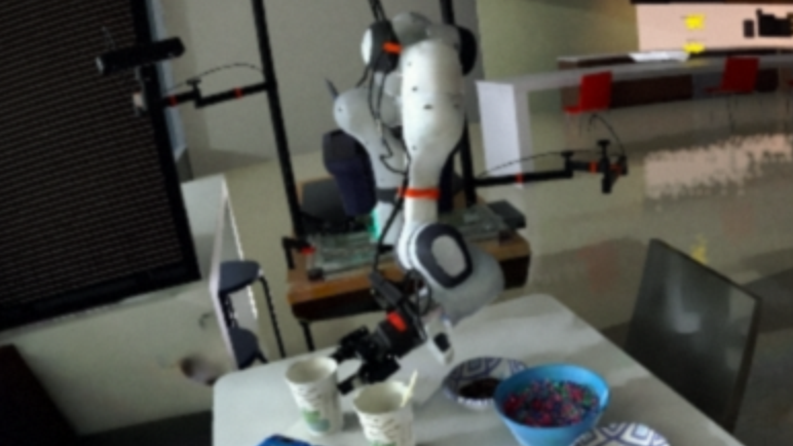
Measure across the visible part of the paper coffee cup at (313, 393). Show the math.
Real span ≈ 13.5 cm
Edges: (309, 357), (319, 437)
Apparent span = √((319 - 309)² + (437 - 357)²) = 81 px
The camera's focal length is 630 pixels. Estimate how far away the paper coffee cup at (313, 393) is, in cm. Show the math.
Depth = focal length · real span / apparent span = 630 · 13.5 / 81 = 105.0 cm
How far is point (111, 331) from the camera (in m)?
1.47
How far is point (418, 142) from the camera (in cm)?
104.6
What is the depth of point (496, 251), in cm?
153.3
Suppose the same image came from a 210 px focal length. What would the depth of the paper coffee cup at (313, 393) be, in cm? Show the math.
Depth = focal length · real span / apparent span = 210 · 13.5 / 81 = 35.0 cm
